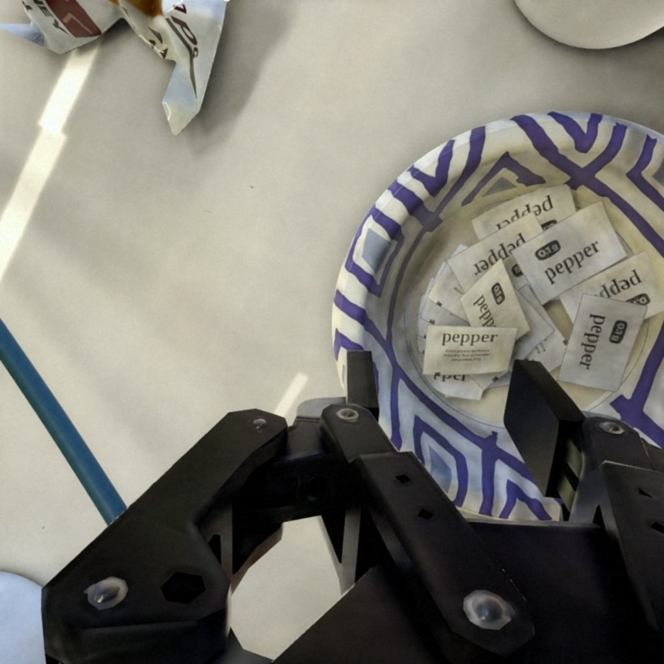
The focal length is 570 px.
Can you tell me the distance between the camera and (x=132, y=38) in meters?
0.23

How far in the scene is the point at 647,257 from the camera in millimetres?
223

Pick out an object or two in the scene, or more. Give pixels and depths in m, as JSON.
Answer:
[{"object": "pepper packet", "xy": [474, 351], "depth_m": 0.230}]

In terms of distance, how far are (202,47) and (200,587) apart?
0.642ft

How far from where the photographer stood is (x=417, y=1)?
21.7cm

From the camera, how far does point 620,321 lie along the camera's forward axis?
0.23m

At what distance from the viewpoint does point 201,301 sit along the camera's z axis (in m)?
0.25

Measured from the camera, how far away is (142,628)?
69 millimetres

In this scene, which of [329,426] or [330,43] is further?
[330,43]

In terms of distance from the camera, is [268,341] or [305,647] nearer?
[305,647]

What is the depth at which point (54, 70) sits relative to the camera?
0.761ft

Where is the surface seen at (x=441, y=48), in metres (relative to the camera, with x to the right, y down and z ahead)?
(0.042, -0.109, 0.220)

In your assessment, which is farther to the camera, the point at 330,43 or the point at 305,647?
the point at 330,43

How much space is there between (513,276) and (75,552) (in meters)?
0.24

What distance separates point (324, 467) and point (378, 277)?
4.14 inches

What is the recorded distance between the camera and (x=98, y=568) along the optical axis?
0.253 ft

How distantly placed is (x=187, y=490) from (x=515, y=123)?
16.0 cm

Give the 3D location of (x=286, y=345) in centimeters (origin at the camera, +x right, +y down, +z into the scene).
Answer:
(-2.0, 0.6, 25.0)
